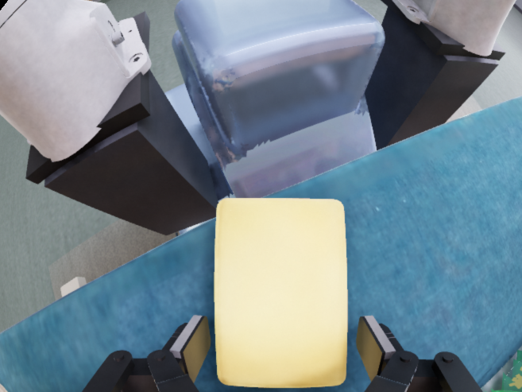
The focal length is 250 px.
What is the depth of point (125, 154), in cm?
21.0
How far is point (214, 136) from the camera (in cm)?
30.5
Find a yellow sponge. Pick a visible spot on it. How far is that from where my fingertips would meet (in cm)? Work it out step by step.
Where the fingertips would meet: pixel (283, 327), depth ≈ 13.3 cm
Yellow sponge: pixel (284, 277), depth ≈ 12.7 cm
Ahead = object depth − fingertip depth = 12.7 − 13.3 = -0.6 cm
Right of the fingertips ≈ 0.1 cm
Down from the fingertips ≈ -3.2 cm
Distance = √(ahead² + right² + down²) = √((-0.6)² + 0.1² + (-3.2)²) = 3.3 cm
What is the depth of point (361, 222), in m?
0.168
